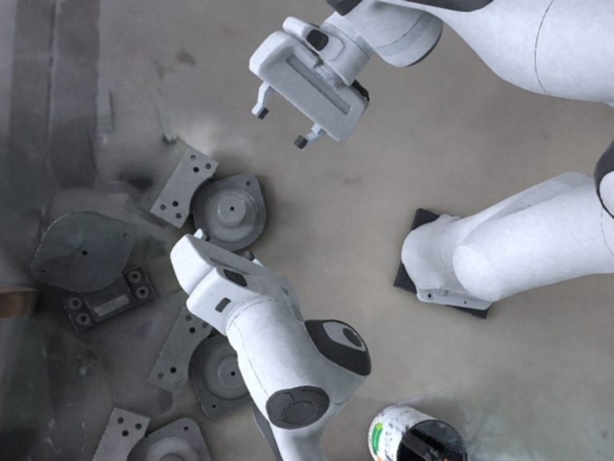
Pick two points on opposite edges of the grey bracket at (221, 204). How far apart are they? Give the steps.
True size ≈ 19.8 cm
Endpoints: (168, 180), (264, 224)
Size in the image = √((264 − 168)² + (224 − 180)²) = 106 px
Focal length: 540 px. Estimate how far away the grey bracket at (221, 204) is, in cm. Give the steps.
Depth = focal length × true size / size in the image = 540 × 19.8 / 106 = 100.9 cm
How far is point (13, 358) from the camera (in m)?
0.95
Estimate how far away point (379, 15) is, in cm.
67.0
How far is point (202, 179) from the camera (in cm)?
101.9
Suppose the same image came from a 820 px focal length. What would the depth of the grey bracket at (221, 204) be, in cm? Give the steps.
Depth = focal length × true size / size in the image = 820 × 19.8 / 106 = 153.2 cm
